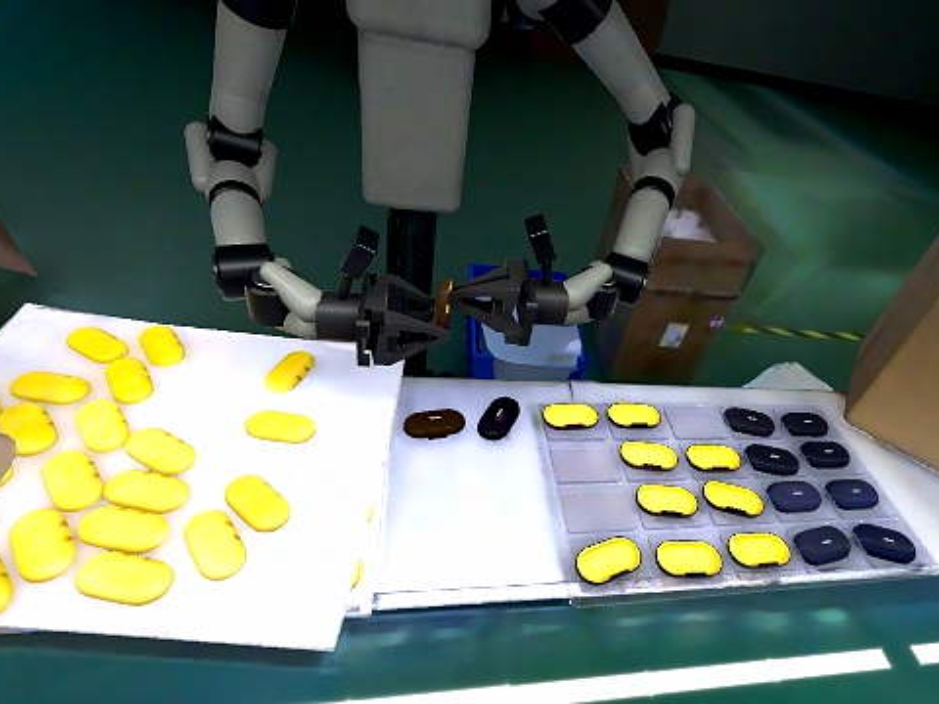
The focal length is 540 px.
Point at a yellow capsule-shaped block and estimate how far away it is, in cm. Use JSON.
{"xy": [151, 585], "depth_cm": 49.5}
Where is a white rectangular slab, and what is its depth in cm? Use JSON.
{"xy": [188, 403], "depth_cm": 66.6}
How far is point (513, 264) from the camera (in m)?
0.659
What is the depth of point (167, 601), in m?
0.497
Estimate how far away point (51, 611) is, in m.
0.474
